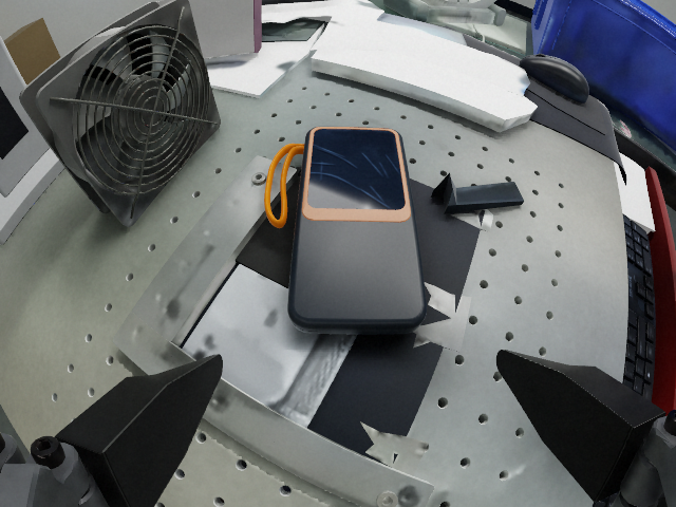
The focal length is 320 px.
Estimate how much forward motion is left before the fingertips draw even with the black clip @ (455, 194). Measure in millimeters.
=> 107 millimeters.
my fingertips and the fan @ (107, 86), less than 400 millimeters apart?
=> Yes.
Horizontally speaking, is the black mouse @ (564, 85) right of the tool tip?
=> Yes.
